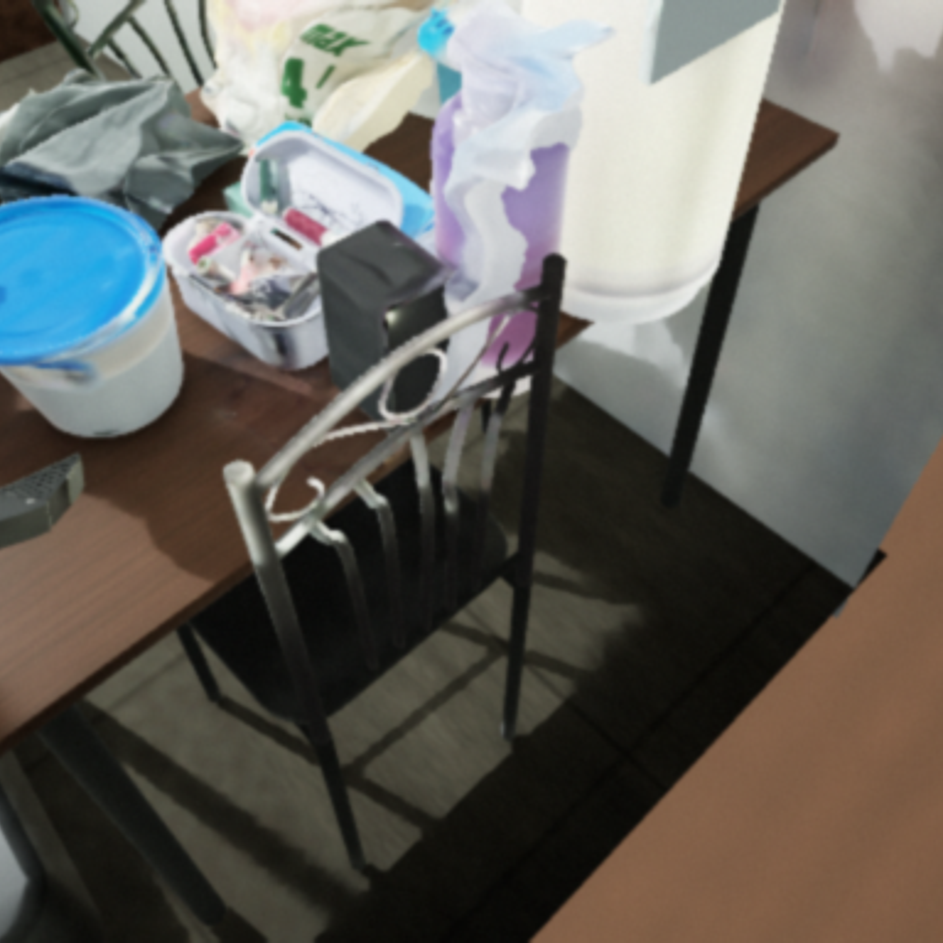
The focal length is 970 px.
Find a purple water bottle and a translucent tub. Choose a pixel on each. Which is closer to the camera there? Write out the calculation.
Purple water bottle: pixel (529, 121), depth ≈ 66.6 cm
Translucent tub: pixel (114, 381), depth ≈ 81.4 cm
Depths: 66.6 < 81.4
Closer: purple water bottle
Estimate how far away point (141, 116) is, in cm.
104.5
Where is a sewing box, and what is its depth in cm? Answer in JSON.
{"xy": [332, 168], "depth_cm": 97.4}
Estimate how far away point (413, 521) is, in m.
1.127
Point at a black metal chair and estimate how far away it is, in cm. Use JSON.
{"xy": [376, 602], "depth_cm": 106.0}
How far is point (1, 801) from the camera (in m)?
1.104
